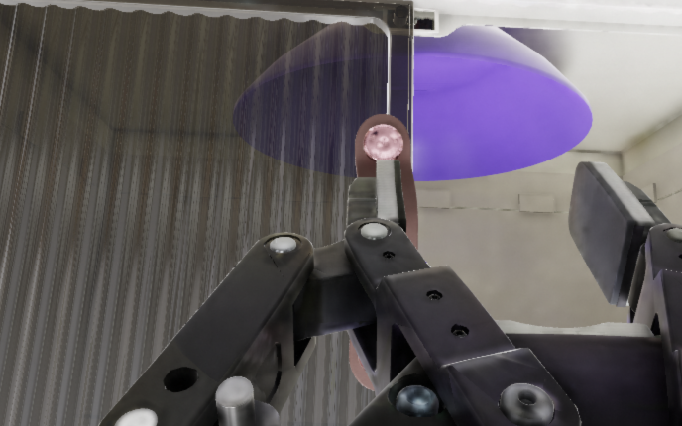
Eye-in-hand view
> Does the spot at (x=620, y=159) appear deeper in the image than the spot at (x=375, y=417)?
yes
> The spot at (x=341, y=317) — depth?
12.4 centimetres
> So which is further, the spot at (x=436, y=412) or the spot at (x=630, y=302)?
the spot at (x=630, y=302)
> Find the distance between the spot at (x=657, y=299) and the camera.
10.1 centimetres
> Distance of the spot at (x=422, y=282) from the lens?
9.9 centimetres
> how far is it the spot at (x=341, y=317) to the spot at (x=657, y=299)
5.8 centimetres
